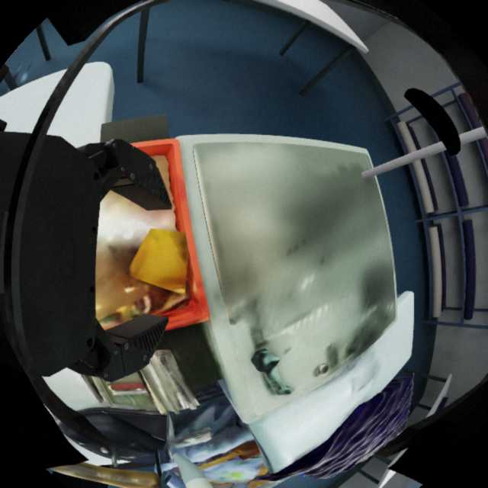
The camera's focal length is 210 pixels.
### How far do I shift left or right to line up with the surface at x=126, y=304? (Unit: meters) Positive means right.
-0.067

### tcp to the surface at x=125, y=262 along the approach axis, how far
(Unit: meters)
0.019

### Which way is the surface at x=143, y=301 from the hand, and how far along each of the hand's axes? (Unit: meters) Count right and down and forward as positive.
(-0.045, 0.049, 0.030)

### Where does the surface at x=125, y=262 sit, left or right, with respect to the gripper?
left

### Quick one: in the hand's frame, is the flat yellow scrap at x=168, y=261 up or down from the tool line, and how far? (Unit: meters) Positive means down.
-0.003

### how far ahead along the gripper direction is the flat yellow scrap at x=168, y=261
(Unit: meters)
0.039

